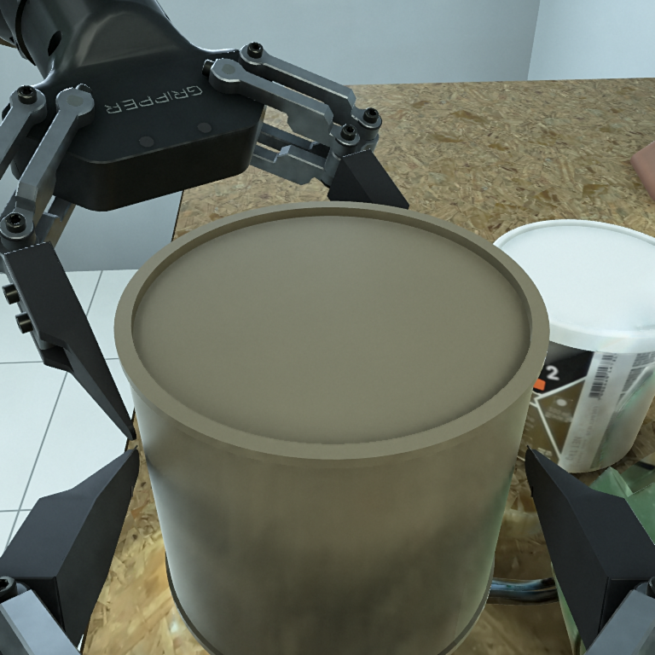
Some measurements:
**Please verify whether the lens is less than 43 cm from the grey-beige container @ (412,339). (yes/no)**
yes

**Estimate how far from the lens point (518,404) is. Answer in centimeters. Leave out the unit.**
16.0

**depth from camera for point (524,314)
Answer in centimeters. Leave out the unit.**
18.2

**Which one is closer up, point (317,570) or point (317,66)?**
point (317,570)

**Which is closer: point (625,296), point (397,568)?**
point (397,568)

